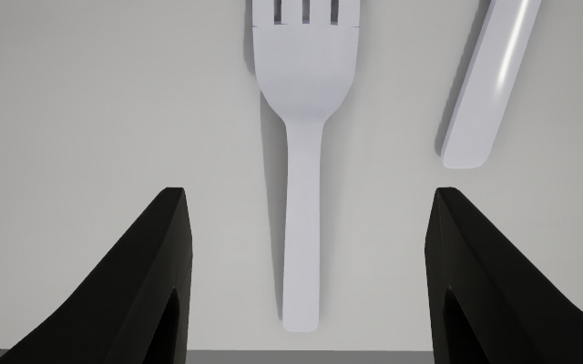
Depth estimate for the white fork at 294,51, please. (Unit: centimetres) I'd say 15.1 cm.
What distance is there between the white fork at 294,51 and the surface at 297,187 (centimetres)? About 3.7 cm, straight-line.
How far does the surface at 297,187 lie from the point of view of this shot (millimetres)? 171 mm.
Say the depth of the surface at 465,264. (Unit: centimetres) The camera is 8.3 cm from the surface at 465,264.
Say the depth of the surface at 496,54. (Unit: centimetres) Maybe 15.1 cm.
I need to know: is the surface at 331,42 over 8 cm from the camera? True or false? true
